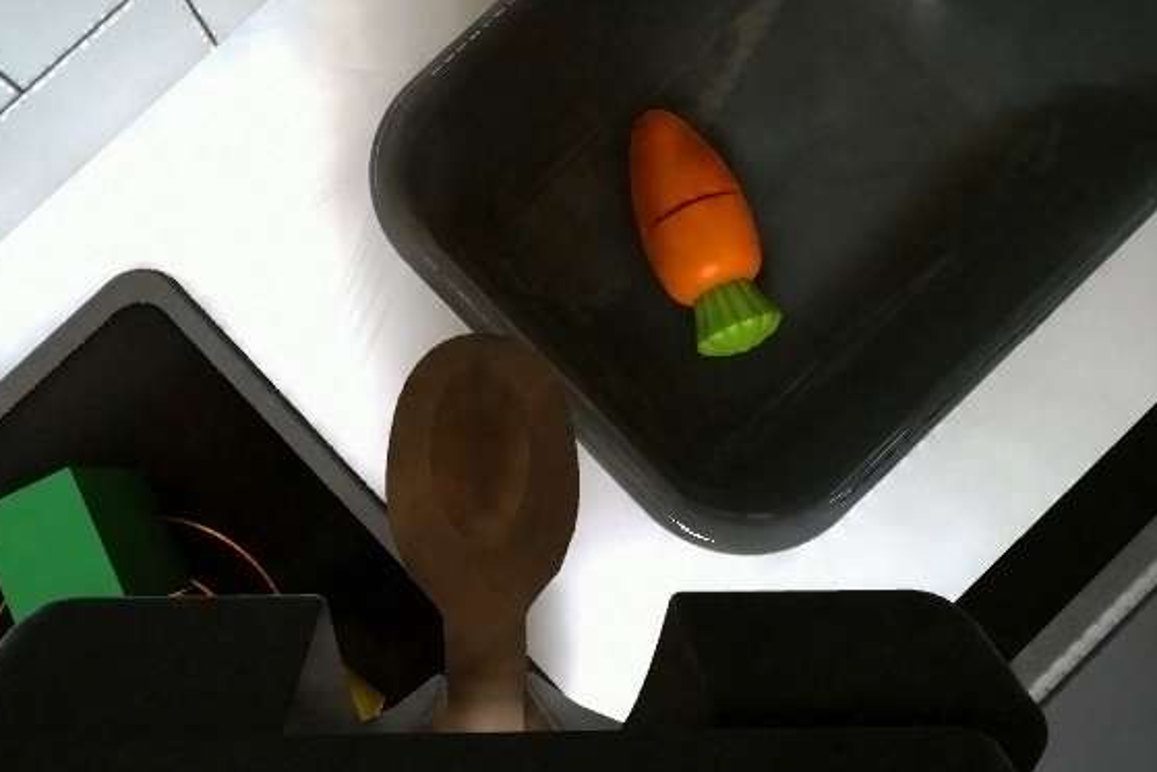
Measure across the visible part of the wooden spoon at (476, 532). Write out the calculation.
Real size ≈ 3.4 cm
Opposite edges: (391, 532), (572, 532)
Apparent size = 572 − 391 = 181 px
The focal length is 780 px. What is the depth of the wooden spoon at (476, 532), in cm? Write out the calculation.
Distance = focal length × real size ÷ apparent size = 780 × 3.4 ÷ 181 = 14.7 cm
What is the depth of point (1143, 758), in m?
0.332
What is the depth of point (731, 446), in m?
0.284
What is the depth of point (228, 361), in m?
0.229
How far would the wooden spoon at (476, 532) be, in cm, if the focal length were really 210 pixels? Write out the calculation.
Distance = focal length × real size ÷ apparent size = 210 × 3.4 ÷ 181 = 3.9 cm
